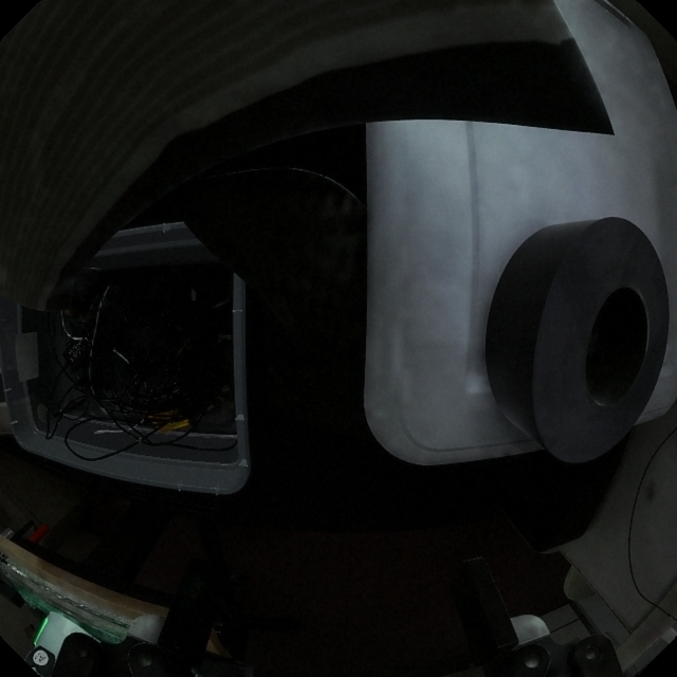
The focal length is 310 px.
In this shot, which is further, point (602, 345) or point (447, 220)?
point (602, 345)

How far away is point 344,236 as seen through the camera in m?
0.17

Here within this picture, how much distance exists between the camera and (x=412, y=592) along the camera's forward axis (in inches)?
46.59

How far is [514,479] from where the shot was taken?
57.4 cm

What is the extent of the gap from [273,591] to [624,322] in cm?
167.4

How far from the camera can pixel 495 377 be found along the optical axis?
165mm

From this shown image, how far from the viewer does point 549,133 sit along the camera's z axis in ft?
0.52

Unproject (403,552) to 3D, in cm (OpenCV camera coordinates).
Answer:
(28.8, 94.8, 112.8)

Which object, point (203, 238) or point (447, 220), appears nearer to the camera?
point (447, 220)

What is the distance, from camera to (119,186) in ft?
0.33

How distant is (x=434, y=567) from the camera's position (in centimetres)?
115.8

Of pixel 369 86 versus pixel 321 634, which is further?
pixel 321 634

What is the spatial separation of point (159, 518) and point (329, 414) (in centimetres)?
56.3

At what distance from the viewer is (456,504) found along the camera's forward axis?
0.61 meters

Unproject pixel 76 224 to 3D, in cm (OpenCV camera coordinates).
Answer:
(-13.2, -5.7, 11.0)

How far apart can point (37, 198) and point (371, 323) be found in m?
0.18

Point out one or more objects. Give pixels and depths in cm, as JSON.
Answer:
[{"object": "black cables", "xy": [216, 288], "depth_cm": 48.7}]

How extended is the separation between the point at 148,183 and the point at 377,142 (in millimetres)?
121
